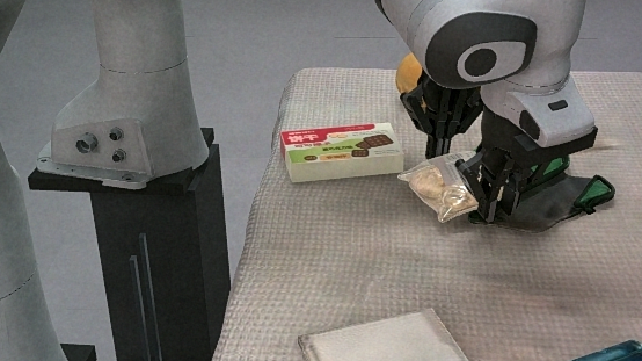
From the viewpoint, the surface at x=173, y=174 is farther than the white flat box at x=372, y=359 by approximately 13.3 inches.
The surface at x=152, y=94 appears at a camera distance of 47.2 inches.
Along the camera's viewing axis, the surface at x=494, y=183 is 42.3 inches out.
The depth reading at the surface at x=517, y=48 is 35.2 inches.
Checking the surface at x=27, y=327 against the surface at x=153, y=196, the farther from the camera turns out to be the surface at x=153, y=196.
